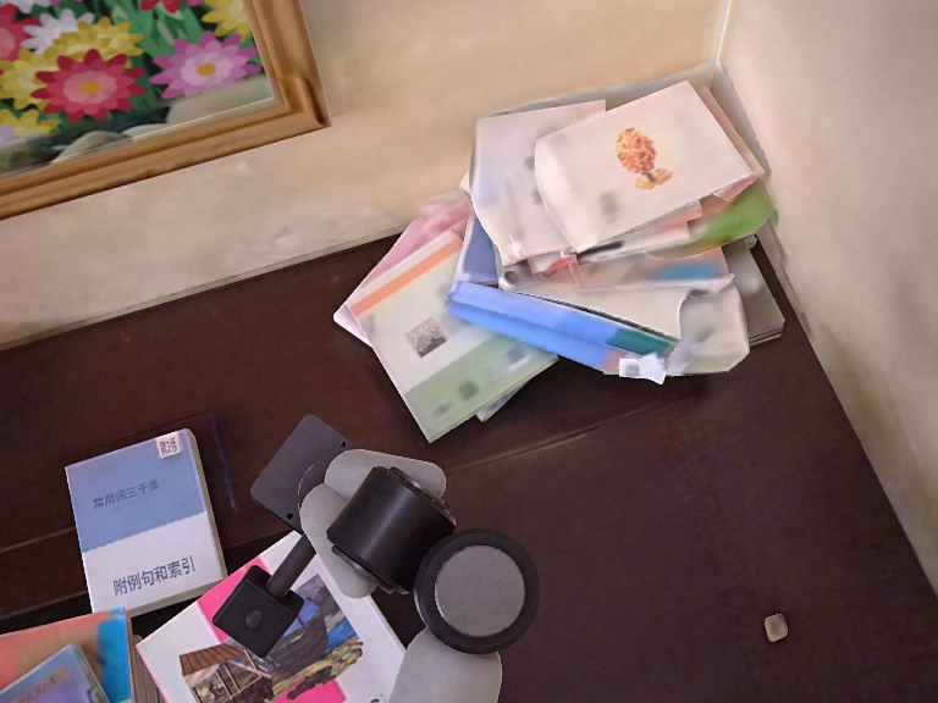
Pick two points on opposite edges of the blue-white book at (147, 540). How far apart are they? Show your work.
Actual span ≈ 18.8 cm
Edges: (125, 447), (163, 607)
Span in the image = √((163 - 125)² + (607 - 447)²) = 164 px
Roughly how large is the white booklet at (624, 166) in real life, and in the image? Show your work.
Actual span ≈ 22.0 cm
Edges: (543, 202), (719, 124)
Span in the image = √((719 - 543)² + (202 - 124)²) = 193 px
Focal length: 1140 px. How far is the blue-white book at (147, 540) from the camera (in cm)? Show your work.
Depth = focal length × actual span / span in the image = 1140 × 18.8 / 164 = 130.7 cm
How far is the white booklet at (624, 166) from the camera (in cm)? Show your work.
Depth = focal length × actual span / span in the image = 1140 × 22.0 / 193 = 129.9 cm
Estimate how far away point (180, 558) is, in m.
1.225
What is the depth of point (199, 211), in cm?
129.9
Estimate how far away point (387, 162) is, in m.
1.326
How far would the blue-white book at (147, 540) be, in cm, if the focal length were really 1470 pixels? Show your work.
Depth = focal length × actual span / span in the image = 1470 × 18.8 / 164 = 168.5 cm
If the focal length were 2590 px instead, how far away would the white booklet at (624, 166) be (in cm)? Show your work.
Depth = focal length × actual span / span in the image = 2590 × 22.0 / 193 = 295.2 cm
